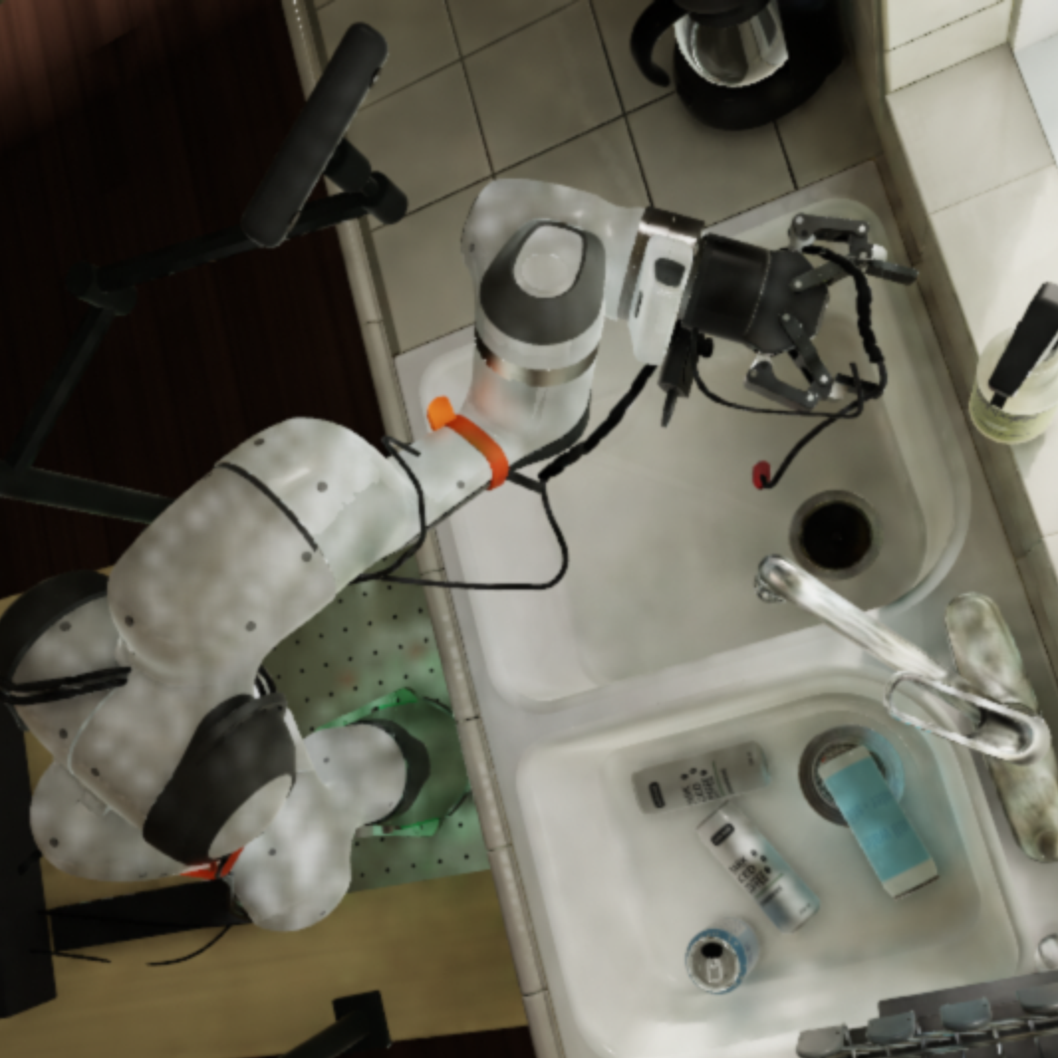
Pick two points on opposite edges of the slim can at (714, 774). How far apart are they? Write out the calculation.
True size ≈ 15.8 cm
Edge pixels: (633, 795), (766, 762)
Size in pixels = √((766 − 633)² + (795 − 762)²) = 137 px
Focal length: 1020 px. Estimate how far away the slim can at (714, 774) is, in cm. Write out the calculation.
Distance = focal length × true size / size in pixels = 1020 × 15.8 / 137 = 117.6 cm
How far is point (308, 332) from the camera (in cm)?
231.1
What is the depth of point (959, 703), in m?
0.876
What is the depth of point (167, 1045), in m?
1.420
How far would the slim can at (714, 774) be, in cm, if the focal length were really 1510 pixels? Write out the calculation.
Distance = focal length × true size / size in pixels = 1510 × 15.8 / 137 = 174.1 cm
